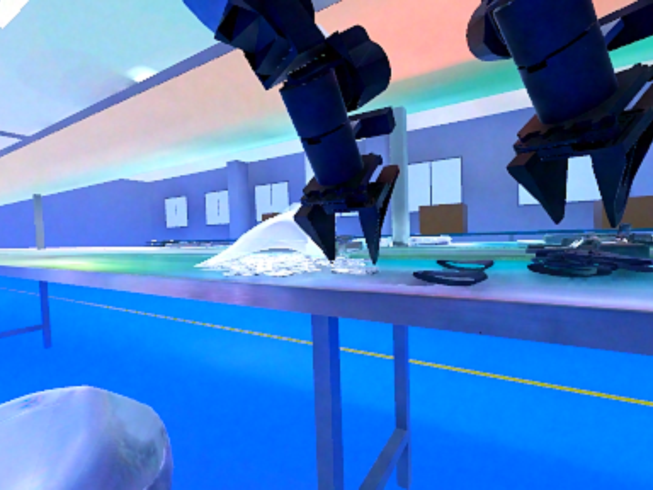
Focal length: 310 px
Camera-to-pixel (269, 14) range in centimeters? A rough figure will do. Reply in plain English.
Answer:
About 26 cm.
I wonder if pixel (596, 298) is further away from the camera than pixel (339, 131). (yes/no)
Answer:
no
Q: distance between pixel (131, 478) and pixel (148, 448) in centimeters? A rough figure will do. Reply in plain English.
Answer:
About 6 cm.
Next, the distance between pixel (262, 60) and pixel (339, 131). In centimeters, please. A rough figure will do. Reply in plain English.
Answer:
I get 10 cm.
